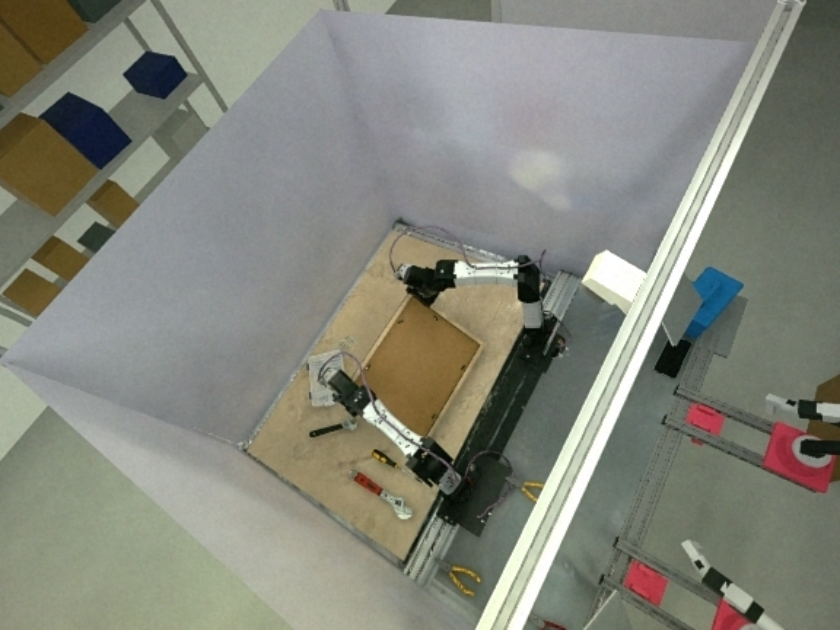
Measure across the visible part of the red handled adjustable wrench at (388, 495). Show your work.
Actual size ≈ 22.3 cm
Edges: (360, 472), (412, 515)
Size in the image = sqrt((412 - 360)^2 + (515 - 472)^2) = 67 px
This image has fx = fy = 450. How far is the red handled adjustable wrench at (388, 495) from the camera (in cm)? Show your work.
Distance = focal length * actual size / size in the image = 450 * 22.3 / 67 = 149.8 cm
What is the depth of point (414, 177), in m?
1.701
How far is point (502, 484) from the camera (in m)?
1.432
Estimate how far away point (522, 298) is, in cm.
130.6
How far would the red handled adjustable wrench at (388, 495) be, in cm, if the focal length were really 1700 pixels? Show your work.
Distance = focal length * actual size / size in the image = 1700 * 22.3 / 67 = 565.8 cm
